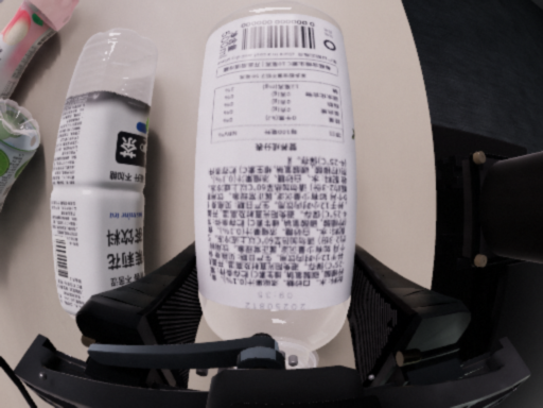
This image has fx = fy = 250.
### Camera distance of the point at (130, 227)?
12.5 cm

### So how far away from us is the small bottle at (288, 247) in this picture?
7.7 cm

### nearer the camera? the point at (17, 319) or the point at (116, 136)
The point at (116, 136)

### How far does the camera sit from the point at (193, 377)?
16.1 cm

